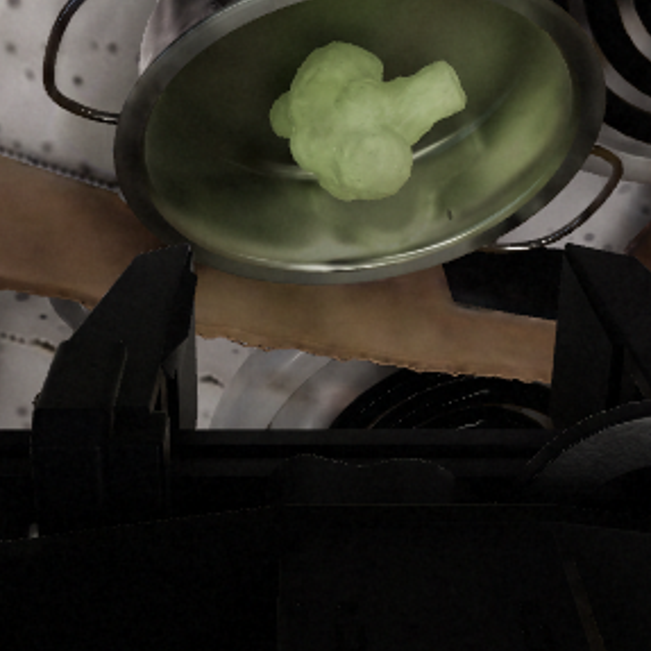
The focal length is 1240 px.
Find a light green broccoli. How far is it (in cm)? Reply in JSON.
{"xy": [373, 123], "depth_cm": 24.0}
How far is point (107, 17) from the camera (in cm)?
25.8
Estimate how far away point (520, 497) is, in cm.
13.0
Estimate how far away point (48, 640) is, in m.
0.126
